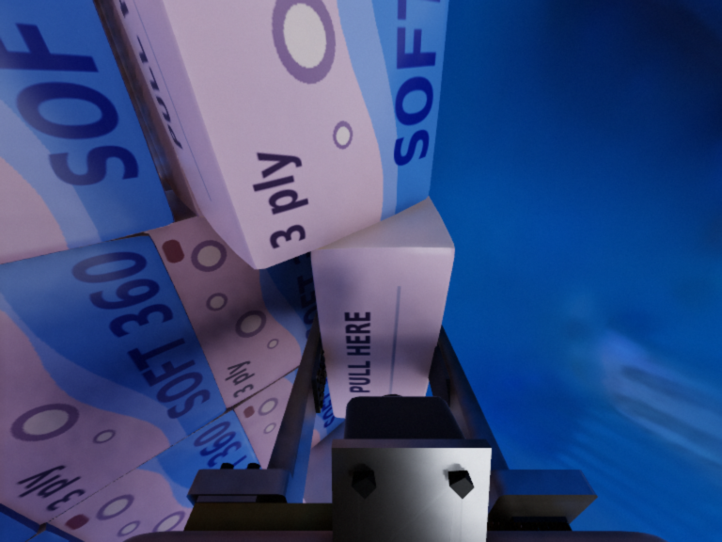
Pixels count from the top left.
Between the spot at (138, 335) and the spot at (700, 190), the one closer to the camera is the spot at (700, 190).
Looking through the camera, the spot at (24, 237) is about 0.083 m away.
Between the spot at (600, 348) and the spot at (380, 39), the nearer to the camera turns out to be the spot at (380, 39).
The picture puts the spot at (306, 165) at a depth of 0.081 m.
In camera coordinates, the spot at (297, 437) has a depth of 0.091 m.
